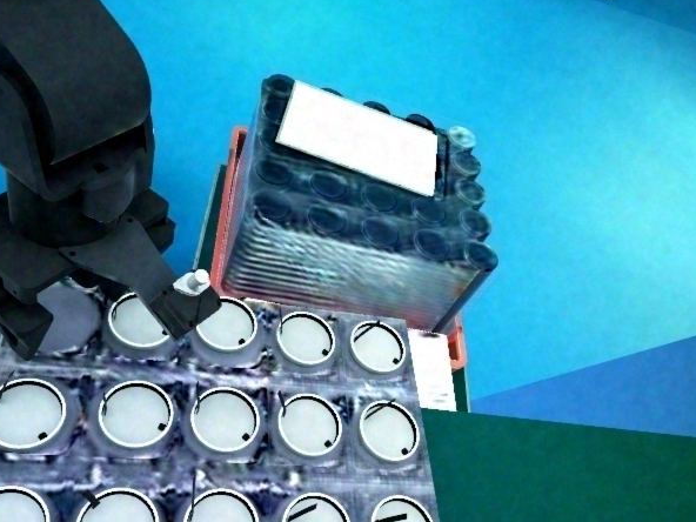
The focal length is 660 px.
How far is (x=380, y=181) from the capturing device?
3.030 ft

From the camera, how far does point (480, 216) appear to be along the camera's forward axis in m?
0.943

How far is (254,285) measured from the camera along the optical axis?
35.70 inches

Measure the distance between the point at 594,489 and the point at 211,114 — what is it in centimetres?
163.3

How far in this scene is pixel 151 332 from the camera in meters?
0.481

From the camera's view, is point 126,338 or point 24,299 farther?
point 126,338

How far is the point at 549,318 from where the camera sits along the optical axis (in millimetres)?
1933

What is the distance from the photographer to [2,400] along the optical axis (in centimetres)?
41.7

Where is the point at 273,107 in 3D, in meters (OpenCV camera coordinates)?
(-0.106, -0.217, 0.937)

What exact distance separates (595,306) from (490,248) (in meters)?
1.267

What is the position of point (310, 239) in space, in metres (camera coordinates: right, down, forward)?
(-0.047, -0.027, 0.834)

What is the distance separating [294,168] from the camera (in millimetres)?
881

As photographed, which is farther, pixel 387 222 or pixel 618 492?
pixel 387 222

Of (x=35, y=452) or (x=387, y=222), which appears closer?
(x=35, y=452)

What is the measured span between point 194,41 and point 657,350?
1748 millimetres

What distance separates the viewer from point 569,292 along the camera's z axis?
2033mm

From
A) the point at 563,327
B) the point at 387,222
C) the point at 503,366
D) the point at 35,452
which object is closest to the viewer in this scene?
the point at 35,452

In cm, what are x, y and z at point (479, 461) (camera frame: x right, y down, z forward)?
(11.9, 18.2, 60.2)

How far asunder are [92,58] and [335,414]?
29.7 cm

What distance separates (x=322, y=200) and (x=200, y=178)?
1025mm

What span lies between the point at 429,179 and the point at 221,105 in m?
1.242

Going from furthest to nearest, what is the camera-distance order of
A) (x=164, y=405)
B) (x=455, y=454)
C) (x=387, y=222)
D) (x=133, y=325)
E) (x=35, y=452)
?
1. (x=387, y=222)
2. (x=455, y=454)
3. (x=133, y=325)
4. (x=164, y=405)
5. (x=35, y=452)

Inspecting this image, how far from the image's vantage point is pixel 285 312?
0.539 meters
